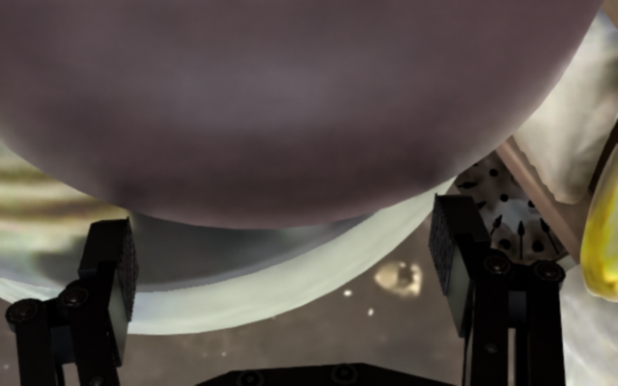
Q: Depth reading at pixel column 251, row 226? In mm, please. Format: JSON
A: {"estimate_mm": 170}
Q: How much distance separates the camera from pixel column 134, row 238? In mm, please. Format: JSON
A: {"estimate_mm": 218}
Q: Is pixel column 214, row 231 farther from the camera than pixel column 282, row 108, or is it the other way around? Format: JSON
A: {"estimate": "pixel column 214, row 231"}
